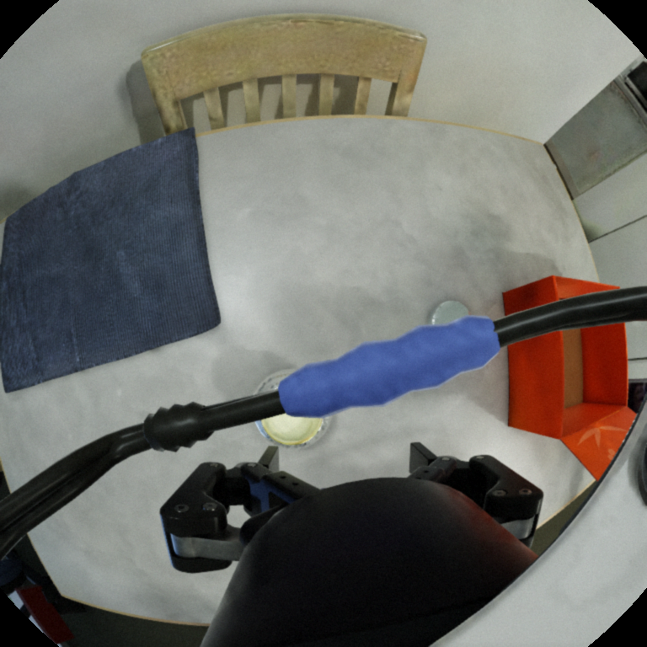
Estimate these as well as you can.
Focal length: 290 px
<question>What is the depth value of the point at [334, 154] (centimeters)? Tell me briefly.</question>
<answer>35.8 centimeters, roughly.</answer>
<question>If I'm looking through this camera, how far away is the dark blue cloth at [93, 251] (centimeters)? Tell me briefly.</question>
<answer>29.9 centimeters or so.</answer>
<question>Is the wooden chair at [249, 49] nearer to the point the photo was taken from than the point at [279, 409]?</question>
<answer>No</answer>
